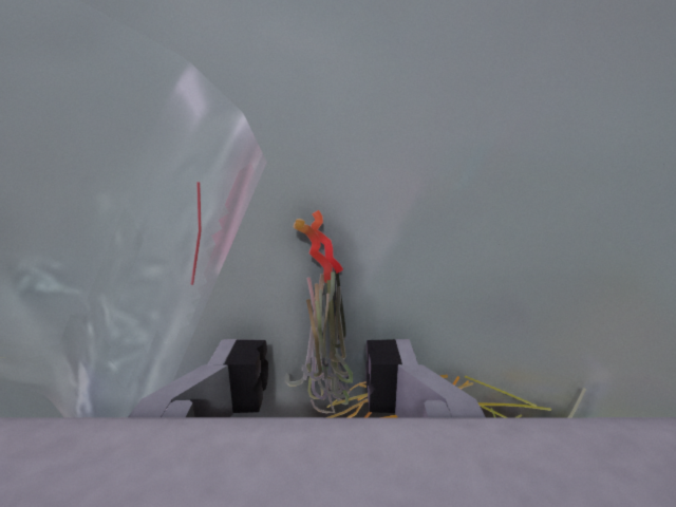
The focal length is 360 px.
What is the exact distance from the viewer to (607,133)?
0.370 feet

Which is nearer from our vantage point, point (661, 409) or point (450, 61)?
point (450, 61)

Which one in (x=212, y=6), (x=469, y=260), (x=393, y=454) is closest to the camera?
(x=393, y=454)

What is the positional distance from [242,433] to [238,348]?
0.05 m

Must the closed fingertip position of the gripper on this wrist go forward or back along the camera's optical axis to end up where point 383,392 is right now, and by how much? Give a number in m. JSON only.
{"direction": "back", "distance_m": 0.018}

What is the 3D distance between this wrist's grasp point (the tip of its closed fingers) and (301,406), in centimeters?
3.2

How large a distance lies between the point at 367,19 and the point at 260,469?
4.50 inches

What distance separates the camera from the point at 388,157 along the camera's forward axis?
11.6cm

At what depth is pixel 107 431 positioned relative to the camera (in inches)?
2.85

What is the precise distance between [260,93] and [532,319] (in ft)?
0.40

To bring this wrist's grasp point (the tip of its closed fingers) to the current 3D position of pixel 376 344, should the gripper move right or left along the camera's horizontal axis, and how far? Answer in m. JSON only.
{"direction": "right", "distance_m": 0.020}

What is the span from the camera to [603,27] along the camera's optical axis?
10.4 centimetres

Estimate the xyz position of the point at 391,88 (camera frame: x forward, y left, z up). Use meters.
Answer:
(0.109, -0.016, 0.050)

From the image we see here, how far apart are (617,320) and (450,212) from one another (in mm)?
76

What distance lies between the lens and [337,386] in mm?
135

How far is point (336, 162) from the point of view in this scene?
11.6cm

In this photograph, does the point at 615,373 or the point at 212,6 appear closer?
the point at 212,6

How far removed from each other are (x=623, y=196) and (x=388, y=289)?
0.08 m

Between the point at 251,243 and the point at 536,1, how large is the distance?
11.1 cm

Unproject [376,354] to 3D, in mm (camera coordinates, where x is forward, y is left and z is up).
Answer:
(115, -12, -32)

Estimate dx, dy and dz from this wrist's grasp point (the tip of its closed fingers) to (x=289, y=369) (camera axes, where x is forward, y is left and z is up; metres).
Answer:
(0.012, 0.011, -0.009)

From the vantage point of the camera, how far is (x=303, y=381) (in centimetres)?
14.3

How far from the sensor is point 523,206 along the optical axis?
4.73 inches

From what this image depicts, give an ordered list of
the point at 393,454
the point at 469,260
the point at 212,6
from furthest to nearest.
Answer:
the point at 469,260
the point at 212,6
the point at 393,454

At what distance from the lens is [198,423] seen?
0.247 feet

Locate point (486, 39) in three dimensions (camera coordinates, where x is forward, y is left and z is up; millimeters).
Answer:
(105, -43, 62)
